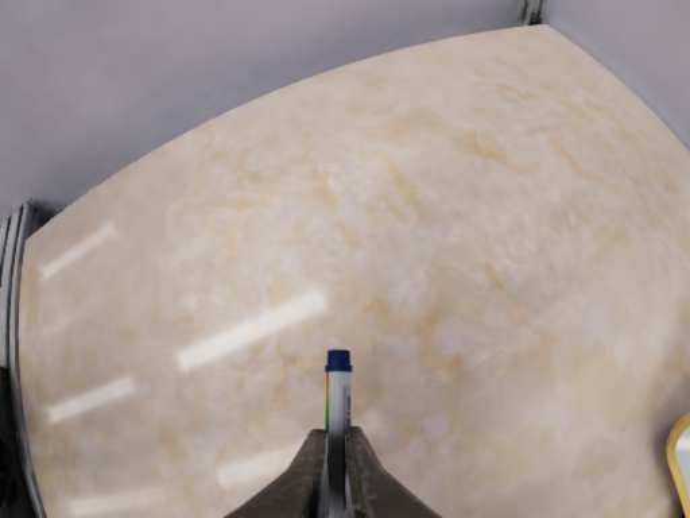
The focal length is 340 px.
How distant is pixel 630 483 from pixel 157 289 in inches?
13.48

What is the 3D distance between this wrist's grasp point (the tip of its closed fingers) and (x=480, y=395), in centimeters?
9.5

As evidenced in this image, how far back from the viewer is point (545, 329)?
17.2 centimetres

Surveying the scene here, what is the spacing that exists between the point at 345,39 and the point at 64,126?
33.2cm

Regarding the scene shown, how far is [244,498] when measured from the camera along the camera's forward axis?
150 mm

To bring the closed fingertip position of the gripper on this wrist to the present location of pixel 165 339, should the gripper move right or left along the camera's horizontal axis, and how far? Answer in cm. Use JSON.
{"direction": "left", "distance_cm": 11.6}

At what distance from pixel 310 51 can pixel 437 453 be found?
1.276 feet

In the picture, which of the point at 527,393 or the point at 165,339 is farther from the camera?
the point at 165,339

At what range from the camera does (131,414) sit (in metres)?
0.17

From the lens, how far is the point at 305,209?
22.5 centimetres

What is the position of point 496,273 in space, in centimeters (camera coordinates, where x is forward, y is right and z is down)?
(19.1, 9.2, 0.9)

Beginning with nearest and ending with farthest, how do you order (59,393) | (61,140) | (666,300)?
(666,300) → (59,393) → (61,140)

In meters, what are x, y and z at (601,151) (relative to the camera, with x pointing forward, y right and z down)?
(0.222, 0.222, -0.093)

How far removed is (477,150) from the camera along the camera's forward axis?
23.2 centimetres

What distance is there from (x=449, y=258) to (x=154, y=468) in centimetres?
23.0

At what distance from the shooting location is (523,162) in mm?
223

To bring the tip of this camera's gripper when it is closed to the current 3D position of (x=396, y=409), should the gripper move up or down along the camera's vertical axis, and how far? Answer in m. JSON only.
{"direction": "down", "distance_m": 0.023}

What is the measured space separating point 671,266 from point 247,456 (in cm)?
32.5

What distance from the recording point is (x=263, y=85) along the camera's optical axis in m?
0.34

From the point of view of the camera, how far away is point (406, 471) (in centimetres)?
15.0

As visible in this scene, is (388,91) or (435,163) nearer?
(435,163)

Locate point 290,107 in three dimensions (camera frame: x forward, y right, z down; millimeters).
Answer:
(274, -48, -134)

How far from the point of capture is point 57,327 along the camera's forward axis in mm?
209

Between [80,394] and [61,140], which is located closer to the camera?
[80,394]

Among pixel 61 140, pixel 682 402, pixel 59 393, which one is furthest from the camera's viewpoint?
pixel 61 140

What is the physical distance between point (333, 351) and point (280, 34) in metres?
0.33

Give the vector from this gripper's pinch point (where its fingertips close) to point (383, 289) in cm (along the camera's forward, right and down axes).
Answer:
(8.7, 2.5, -3.9)
